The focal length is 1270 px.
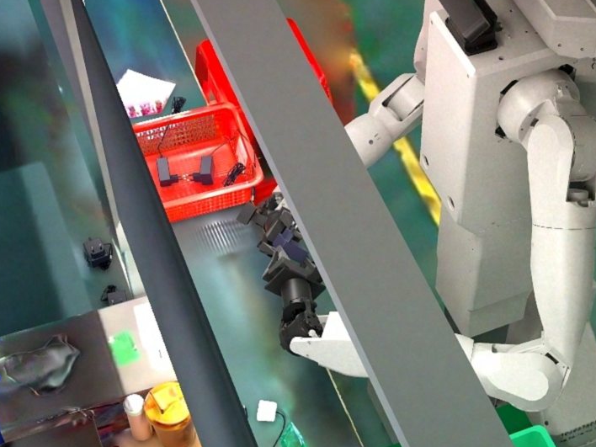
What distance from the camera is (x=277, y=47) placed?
72.01 inches

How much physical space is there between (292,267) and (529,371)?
0.50m

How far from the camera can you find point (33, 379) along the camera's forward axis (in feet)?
8.37

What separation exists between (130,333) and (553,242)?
0.90 metres

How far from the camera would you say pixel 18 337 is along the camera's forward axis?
2627 millimetres

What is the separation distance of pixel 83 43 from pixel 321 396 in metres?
1.02

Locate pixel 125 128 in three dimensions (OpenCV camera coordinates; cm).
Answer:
(-24.3, -13.4, 180.1)

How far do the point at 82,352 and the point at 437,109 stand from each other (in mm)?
868

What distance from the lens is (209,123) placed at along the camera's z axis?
3163 millimetres

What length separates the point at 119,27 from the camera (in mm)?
3474

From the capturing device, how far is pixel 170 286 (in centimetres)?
184.4

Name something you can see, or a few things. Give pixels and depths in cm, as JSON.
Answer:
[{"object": "paper sheet", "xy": [135, 99], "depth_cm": 329.7}, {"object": "dark adapter", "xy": [293, 250], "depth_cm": 253.3}, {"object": "small bottle", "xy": [142, 423], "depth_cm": 254.3}]

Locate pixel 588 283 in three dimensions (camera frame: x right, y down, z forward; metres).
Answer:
(0.517, 0.107, 2.256)

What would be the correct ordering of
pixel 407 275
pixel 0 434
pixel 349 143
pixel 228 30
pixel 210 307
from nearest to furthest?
pixel 407 275
pixel 349 143
pixel 228 30
pixel 0 434
pixel 210 307

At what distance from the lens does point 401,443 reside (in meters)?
1.45

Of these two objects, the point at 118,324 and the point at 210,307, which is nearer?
the point at 118,324

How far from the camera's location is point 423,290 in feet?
5.10

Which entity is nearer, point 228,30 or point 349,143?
point 349,143
